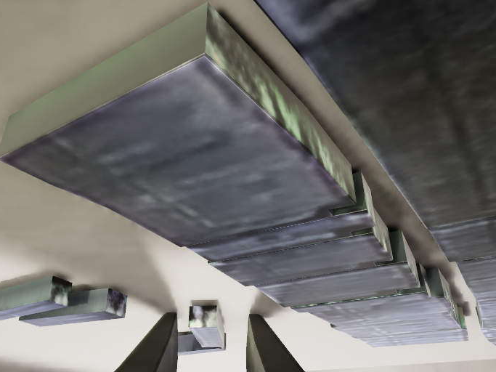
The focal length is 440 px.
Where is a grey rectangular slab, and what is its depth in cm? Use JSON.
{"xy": [461, 238], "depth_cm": 5.5}
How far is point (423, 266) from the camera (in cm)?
8.0
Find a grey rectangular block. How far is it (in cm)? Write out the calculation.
Position in the image: (348, 255)
Edges: (236, 281), (388, 232)
Apparent size = √((388 − 236)² + (281 − 232)²) = 160 px
True size ≈ 2.4 cm
Distance from the camera = focal length × true size / apparent size = 440 × 2.4 / 160 = 6.6 cm
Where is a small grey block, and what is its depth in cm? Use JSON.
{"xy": [210, 319], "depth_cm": 10.1}
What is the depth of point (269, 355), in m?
0.09
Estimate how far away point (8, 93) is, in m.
0.04
